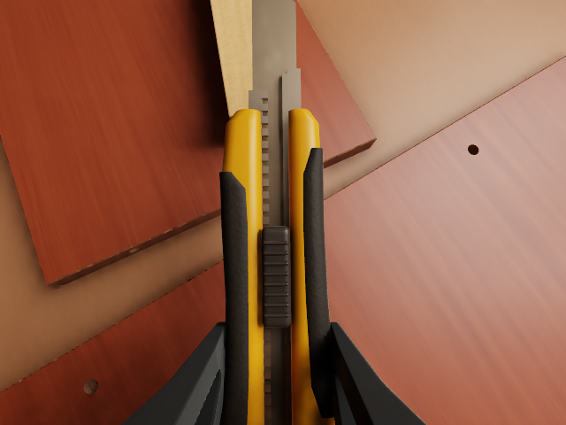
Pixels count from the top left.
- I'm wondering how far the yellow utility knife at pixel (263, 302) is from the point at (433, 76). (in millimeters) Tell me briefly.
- Roughly 237 mm.
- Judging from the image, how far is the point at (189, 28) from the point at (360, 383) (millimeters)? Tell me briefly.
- Somewhere around 249 mm.
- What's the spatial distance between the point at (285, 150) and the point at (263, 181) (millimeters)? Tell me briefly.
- About 14 mm apart.
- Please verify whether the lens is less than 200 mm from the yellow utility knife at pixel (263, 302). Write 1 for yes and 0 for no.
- 1
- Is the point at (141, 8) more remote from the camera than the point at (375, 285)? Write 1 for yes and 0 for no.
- 1
